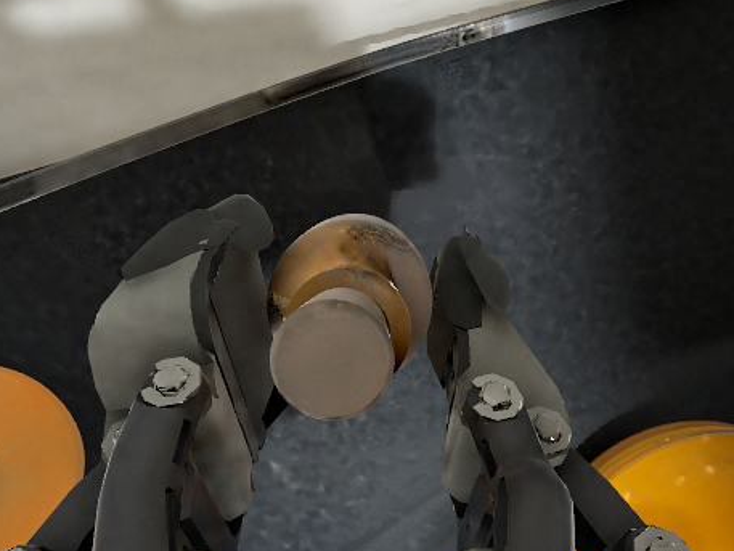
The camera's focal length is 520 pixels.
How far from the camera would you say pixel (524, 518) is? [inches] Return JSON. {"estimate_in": 2.5}
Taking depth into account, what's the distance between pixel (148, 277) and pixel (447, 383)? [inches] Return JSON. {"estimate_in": 2.7}
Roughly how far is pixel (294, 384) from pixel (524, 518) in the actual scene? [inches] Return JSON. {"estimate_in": 1.3}
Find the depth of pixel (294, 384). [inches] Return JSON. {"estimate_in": 2.5}
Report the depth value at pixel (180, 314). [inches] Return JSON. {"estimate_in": 3.3}
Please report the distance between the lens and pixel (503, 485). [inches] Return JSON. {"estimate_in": 2.8}
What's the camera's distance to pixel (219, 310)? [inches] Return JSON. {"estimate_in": 3.6}
